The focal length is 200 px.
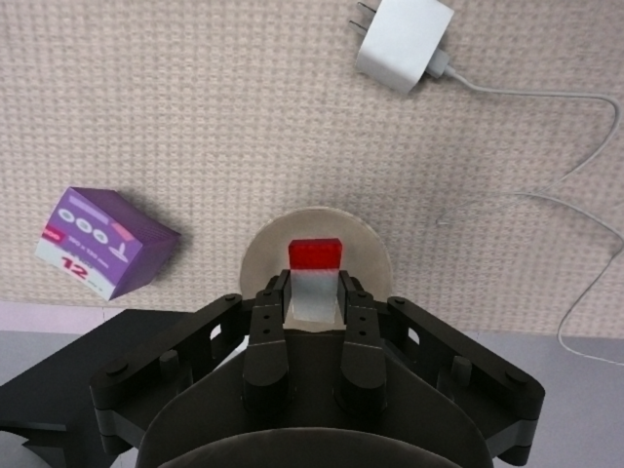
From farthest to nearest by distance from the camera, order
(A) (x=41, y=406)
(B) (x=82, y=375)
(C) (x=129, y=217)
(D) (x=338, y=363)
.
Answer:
(B) (x=82, y=375) → (A) (x=41, y=406) → (C) (x=129, y=217) → (D) (x=338, y=363)

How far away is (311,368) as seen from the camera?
0.215 feet

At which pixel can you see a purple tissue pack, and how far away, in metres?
(90, 227), 0.158 metres

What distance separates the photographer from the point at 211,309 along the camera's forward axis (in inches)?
3.78

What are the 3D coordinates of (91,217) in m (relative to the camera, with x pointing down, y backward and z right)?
(-0.012, -0.157, -0.170)

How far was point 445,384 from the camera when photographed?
0.068m

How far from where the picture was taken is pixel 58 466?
244 mm

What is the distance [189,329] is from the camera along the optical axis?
0.269 ft

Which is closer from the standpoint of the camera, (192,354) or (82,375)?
(192,354)

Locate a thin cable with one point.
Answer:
(617, 116)

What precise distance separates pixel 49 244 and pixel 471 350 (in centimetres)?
27.9

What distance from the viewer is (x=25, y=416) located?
257mm

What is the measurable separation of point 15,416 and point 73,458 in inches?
3.65

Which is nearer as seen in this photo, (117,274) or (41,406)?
(117,274)

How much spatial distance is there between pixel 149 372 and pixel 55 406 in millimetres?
401

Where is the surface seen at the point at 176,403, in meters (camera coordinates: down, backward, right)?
(0.045, -0.054, -0.036)

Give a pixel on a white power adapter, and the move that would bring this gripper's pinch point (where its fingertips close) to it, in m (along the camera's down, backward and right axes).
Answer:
[399,39], offset (-0.174, 0.009, 0.059)

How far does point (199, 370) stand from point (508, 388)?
0.106 metres

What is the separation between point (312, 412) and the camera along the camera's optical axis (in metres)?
0.052

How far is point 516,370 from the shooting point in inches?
2.46
